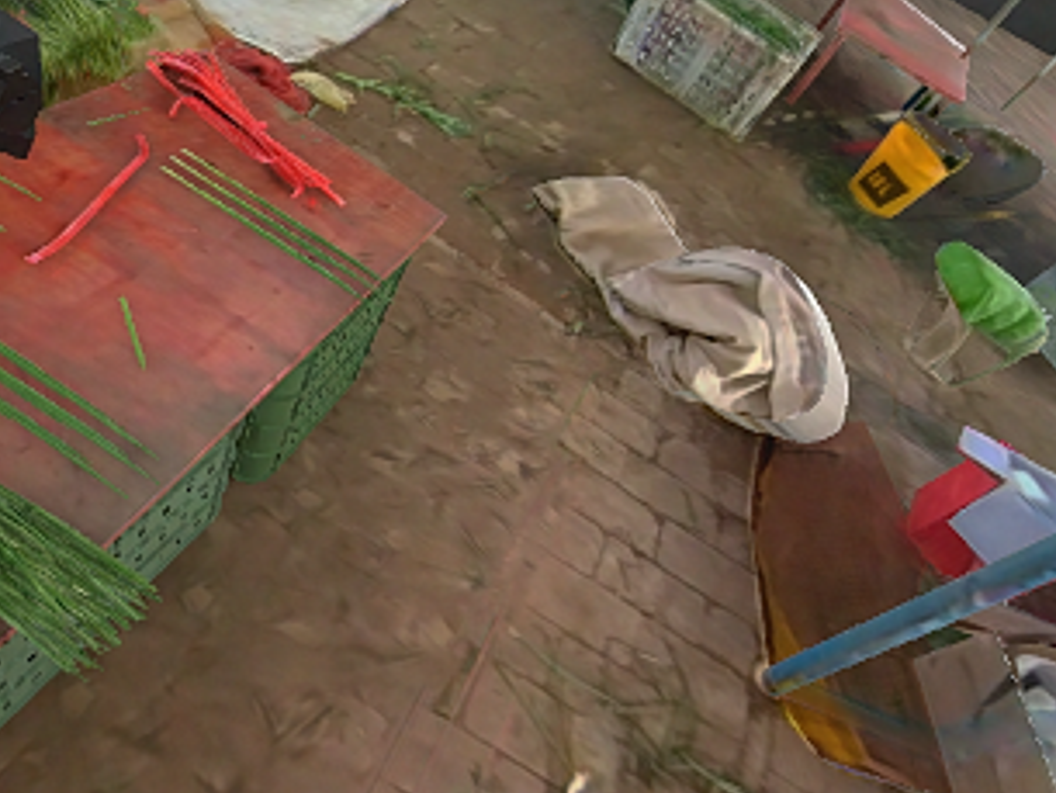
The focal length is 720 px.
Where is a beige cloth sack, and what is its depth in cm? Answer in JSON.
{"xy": [680, 309], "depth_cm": 180.0}
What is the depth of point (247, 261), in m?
0.991
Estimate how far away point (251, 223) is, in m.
1.029
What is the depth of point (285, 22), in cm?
207.4
